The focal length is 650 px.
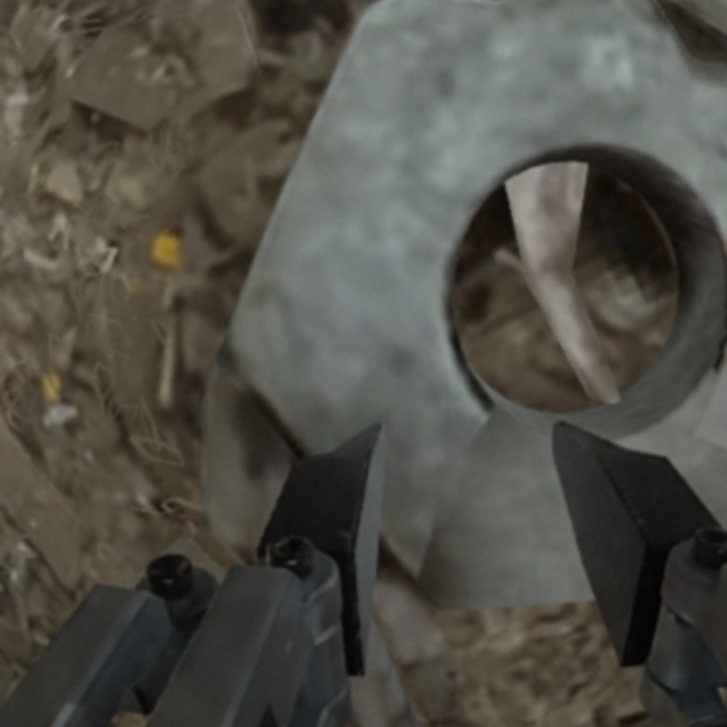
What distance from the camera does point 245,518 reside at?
0.643 feet

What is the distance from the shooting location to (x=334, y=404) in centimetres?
15.6

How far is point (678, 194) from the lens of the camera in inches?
5.93

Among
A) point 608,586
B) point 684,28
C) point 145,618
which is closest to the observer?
point 145,618

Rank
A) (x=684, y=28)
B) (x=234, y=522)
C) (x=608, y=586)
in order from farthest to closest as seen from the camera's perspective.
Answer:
1. (x=234, y=522)
2. (x=684, y=28)
3. (x=608, y=586)

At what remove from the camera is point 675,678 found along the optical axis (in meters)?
0.064

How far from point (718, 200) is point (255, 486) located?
154 millimetres

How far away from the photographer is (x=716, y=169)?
5.49 inches

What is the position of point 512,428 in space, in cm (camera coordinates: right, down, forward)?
(3.6, 1.6, 15.3)

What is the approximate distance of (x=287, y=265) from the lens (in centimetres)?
15.2

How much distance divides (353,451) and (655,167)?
10.7 centimetres

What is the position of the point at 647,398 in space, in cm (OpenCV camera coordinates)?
(7.9, 0.9, 16.7)

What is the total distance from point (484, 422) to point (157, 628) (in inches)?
4.37

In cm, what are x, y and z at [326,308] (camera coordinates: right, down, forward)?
(-0.9, -1.3, 15.3)

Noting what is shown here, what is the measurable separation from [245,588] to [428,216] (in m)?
0.112

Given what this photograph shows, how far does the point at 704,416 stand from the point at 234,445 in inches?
5.33

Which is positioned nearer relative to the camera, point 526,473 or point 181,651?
point 181,651

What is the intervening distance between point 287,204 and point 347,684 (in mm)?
110

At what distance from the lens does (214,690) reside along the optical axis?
4.1cm

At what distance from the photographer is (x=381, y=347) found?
0.153m

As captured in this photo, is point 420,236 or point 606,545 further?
point 420,236

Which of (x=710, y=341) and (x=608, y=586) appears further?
(x=710, y=341)

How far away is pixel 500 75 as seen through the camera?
0.464 ft
